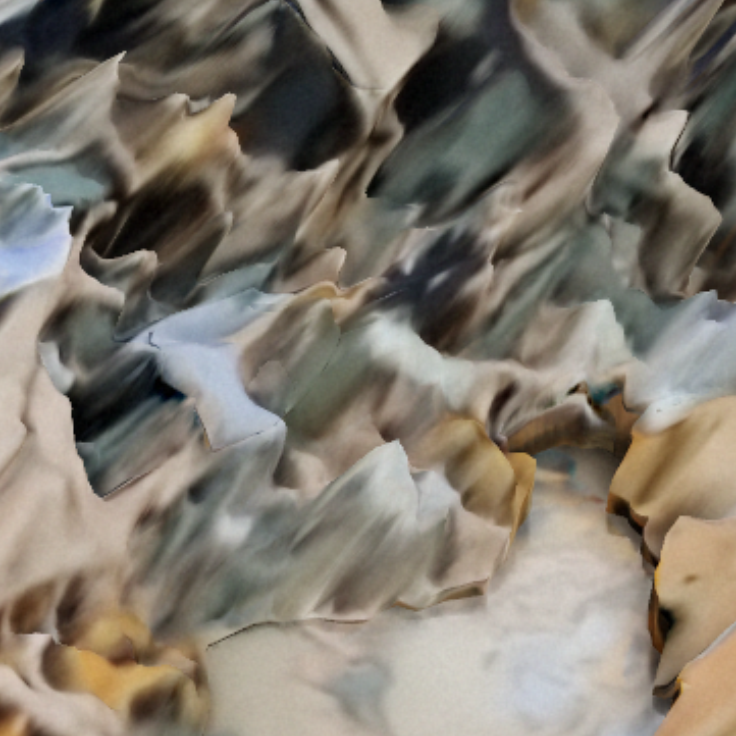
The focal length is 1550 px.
[request] Find the true width of the pale blue scrap at pixel (255,384). In centimetres, please.
[reply] about 6.1 cm
[request] I'd like the distance from the camera to the pale blue scrap at pixel (255,384). In centimetres, please.
[reply] about 52.1 cm
